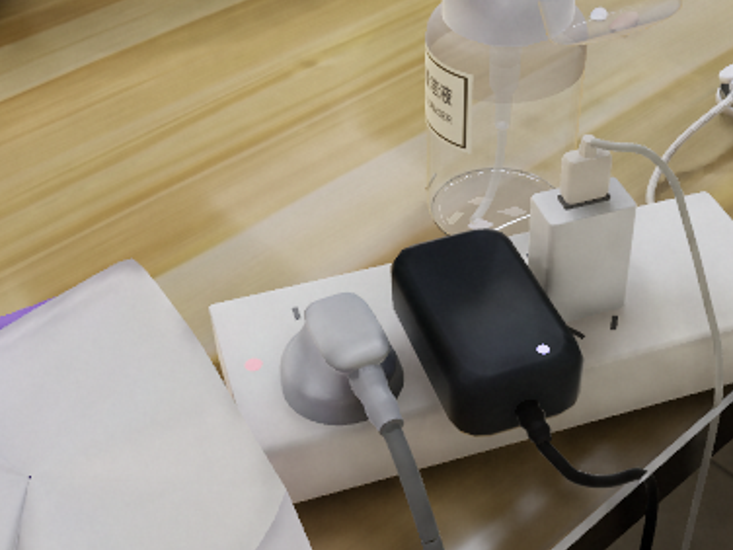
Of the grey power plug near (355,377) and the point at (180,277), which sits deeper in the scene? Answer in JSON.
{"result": "point at (180,277)"}
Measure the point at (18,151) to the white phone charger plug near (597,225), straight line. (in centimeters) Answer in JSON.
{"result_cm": 28.1}
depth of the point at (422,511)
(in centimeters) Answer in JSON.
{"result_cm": 30.2}
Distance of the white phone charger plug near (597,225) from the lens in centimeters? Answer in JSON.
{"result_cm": 34.2}
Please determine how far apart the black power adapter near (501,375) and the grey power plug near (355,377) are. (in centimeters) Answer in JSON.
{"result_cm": 4.1}
